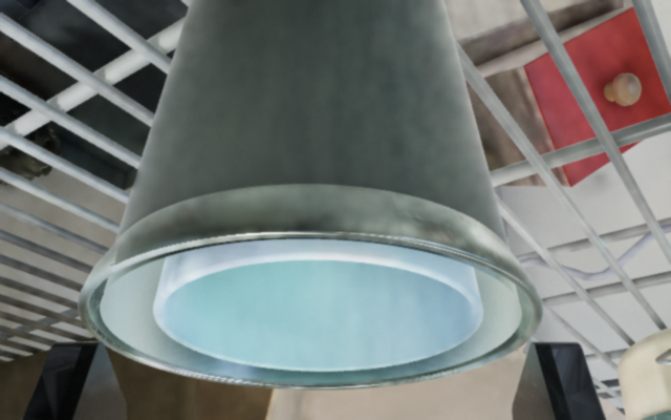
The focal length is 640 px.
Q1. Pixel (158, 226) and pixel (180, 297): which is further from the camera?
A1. Pixel (180, 297).

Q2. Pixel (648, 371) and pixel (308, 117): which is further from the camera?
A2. Pixel (648, 371).

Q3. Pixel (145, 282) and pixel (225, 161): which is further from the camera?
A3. Pixel (145, 282).

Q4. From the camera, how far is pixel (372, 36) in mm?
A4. 101 millimeters.

